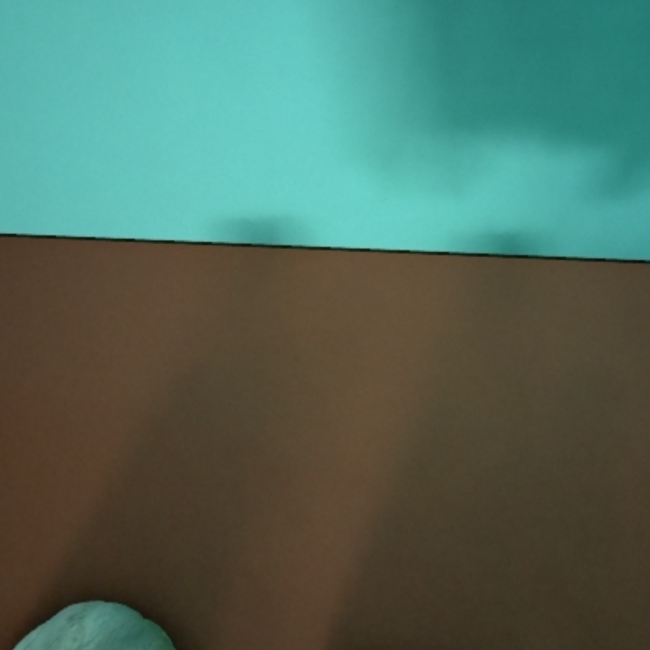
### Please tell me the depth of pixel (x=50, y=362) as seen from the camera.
243 millimeters.

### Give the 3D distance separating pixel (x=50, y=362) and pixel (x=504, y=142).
177 millimeters.

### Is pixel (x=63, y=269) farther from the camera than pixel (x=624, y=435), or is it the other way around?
Pixel (x=63, y=269).

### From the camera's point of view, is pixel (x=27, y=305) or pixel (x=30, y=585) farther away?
Pixel (x=27, y=305).

